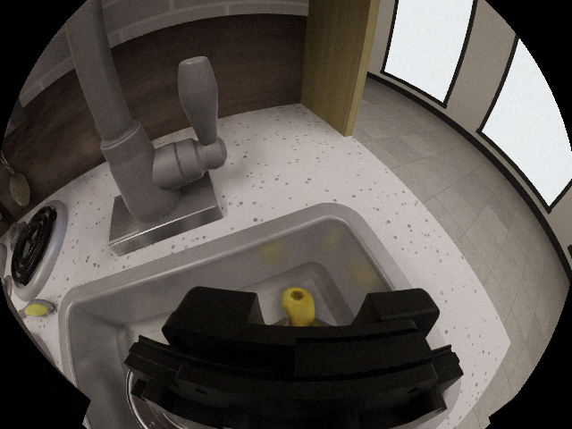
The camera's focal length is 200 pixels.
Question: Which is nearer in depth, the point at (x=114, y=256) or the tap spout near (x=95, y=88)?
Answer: tap spout near (x=95, y=88)

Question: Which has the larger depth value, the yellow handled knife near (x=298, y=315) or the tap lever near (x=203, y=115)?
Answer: yellow handled knife

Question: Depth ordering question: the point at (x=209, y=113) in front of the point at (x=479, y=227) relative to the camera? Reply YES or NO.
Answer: YES

